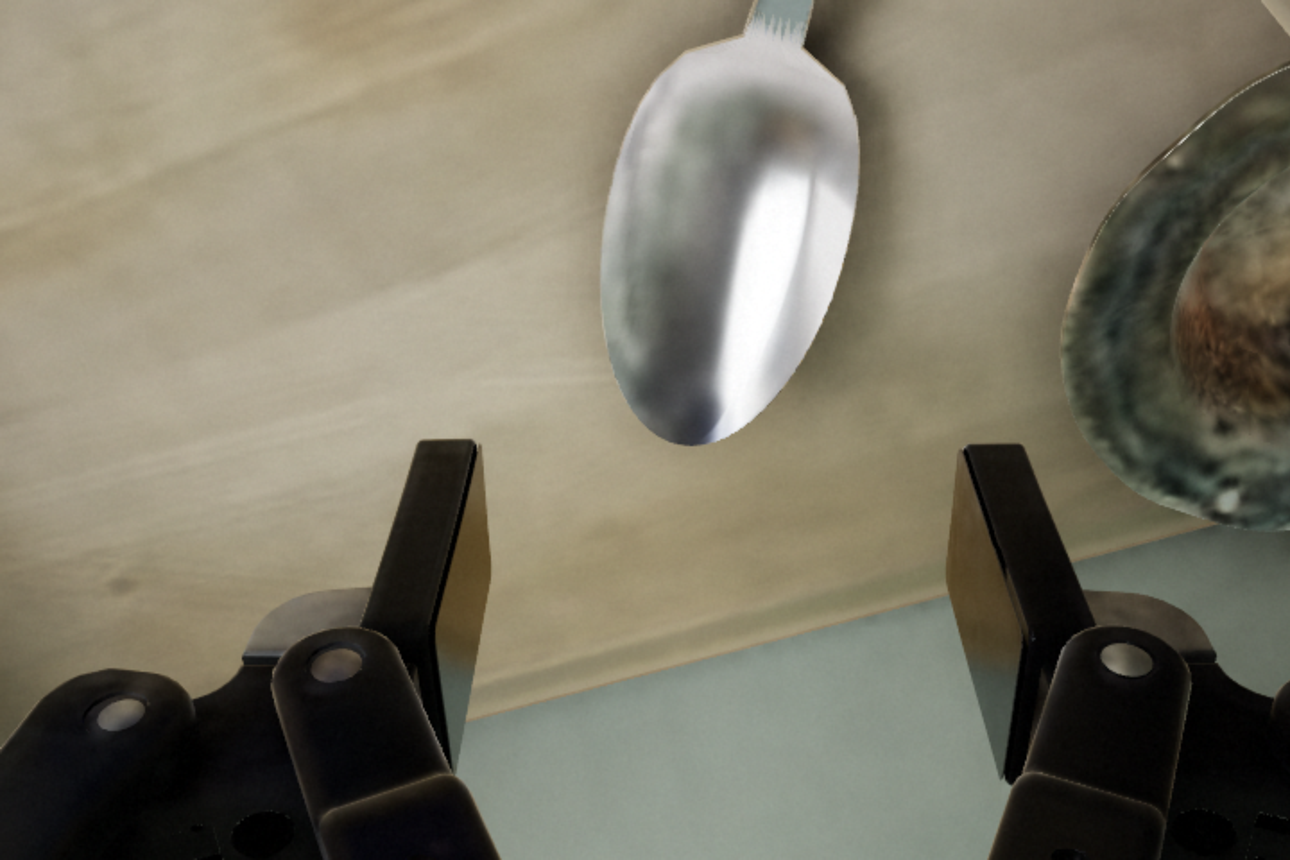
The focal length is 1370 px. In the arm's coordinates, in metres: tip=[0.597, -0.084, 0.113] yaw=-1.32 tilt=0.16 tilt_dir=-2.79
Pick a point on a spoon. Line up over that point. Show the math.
Spoon: at (731, 287)
Where the gripper would land: (706, 235)
Error right in the image ≈ 0.003 m
Error up in the image ≈ -0.007 m
Image right, in the arm's axes = (cos(yaw), sin(yaw)) = (cos(-1.32), sin(-1.32)) = (0.248, -0.969)
Image up, in the arm's axes = (-sin(yaw), cos(yaw)) = (0.969, 0.248)
Move = error right * image right + error up * image up = 0.003 * (0.248, -0.969) + (-0.007) * (0.969, 0.248) = (-0.006, -0.005) m
Goal = tip + move = (0.597, -0.084) + (-0.006, -0.005) = (0.591, -0.089) m
Distance to move = sqrt((-0.006)^2 + (-0.005)^2) = 0.008 m
Lined up already (within 0.02 m)? 0.008 < 0.02, so yes
